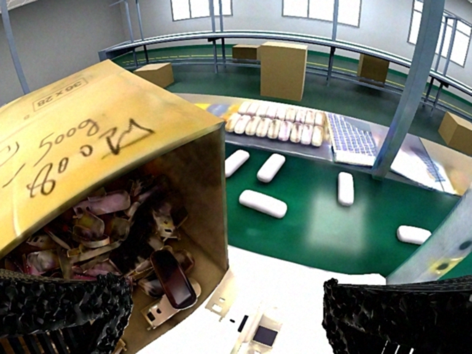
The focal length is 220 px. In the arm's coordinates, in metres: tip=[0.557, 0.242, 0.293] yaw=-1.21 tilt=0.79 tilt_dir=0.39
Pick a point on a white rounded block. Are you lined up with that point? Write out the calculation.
White rounded block: pixel (268, 208)
Going straight down, the gripper lands at: (238, 338)
Error right in the picture: about 0.060 m
Error up in the picture: about 0.236 m
Picture right, in the arm's axes = (cos(yaw), sin(yaw)) = (cos(-1.21), sin(-1.21)) = (0.353, -0.936)
Picture up, in the arm's axes = (-sin(yaw), cos(yaw)) = (0.936, 0.353)
Move = error right * picture right + error up * picture up = 0.060 * (0.353, -0.936) + 0.236 * (0.936, 0.353) = (0.242, 0.027) m
New position = tip + move = (0.557, 0.242) + (0.242, 0.027) = (0.799, 0.269) m
Length of the move = sqrt(0.242^2 + 0.027^2) = 0.244 m
Lined up (within 0.02 m)? 0.244 >= 0.02, so no
